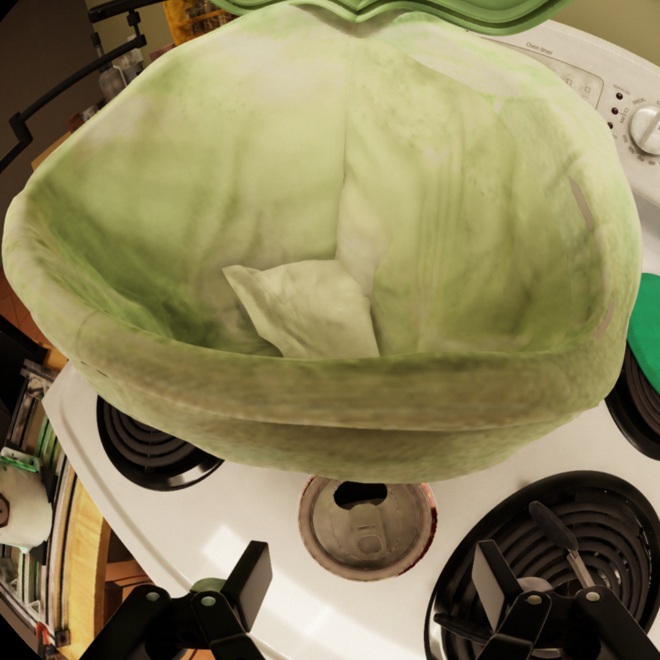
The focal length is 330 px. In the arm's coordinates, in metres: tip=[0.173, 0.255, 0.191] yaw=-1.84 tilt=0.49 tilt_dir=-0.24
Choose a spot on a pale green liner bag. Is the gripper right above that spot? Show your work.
Pale green liner bag: at (334, 160)
Where the gripper would land: (374, 528)
Error right in the picture ≈ -0.027 m
Error up in the picture ≈ 0.238 m
Picture right, in the arm's axes = (cos(yaw), sin(yaw)) = (cos(-1.84), sin(-1.84)) = (-0.266, -0.964)
Picture up, in the arm's axes = (-sin(yaw), cos(yaw)) = (0.964, -0.266)
Move = error right * picture right + error up * picture up = -0.027 * (-0.266, -0.964) + 0.238 * (0.964, -0.266) = (0.237, -0.037) m
New position = tip + move = (0.173, 0.255) + (0.237, -0.037) = (0.410, 0.218) m
Distance to move = sqrt(0.237^2 + (-0.037)^2) = 0.240 m
Lined up (within 0.02 m)? 0.240 >= 0.02, so no
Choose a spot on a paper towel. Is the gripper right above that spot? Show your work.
Paper towel: at (285, 304)
Where the gripper would land: (374, 528)
Error right in the picture ≈ -0.071 m
Error up in the picture ≈ 0.168 m
Picture right, in the arm's axes = (cos(yaw), sin(yaw)) = (cos(-1.84), sin(-1.84)) = (-0.266, -0.964)
Picture up, in the arm's axes = (-sin(yaw), cos(yaw)) = (0.964, -0.266)
Move = error right * picture right + error up * picture up = -0.071 * (-0.266, -0.964) + 0.168 * (0.964, -0.266) = (0.181, 0.024) m
New position = tip + move = (0.173, 0.255) + (0.181, 0.024) = (0.354, 0.279) m
Distance to move = sqrt(0.181^2 + 0.024^2) = 0.183 m
Lined up (within 0.02 m)? 0.183 >= 0.02, so no
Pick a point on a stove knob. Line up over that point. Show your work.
Stove knob: at (652, 137)
Where the gripper would land: (374, 528)
Error right in the picture ≈ 0.259 m
Error up in the picture ≈ 0.268 m
Picture right, in the arm's axes = (cos(yaw), sin(yaw)) = (cos(-1.84), sin(-1.84)) = (-0.266, -0.964)
Picture up, in the arm's axes = (-sin(yaw), cos(yaw)) = (0.964, -0.266)
Move = error right * picture right + error up * picture up = 0.259 * (-0.266, -0.964) + 0.268 * (0.964, -0.266) = (0.189, -0.321) m
New position = tip + move = (0.173, 0.255) + (0.189, -0.321) = (0.362, -0.066) m
Distance to move = sqrt(0.189^2 + (-0.321)^2) = 0.373 m
Already lined up (within 0.02 m)? 0.373 >= 0.02, so no
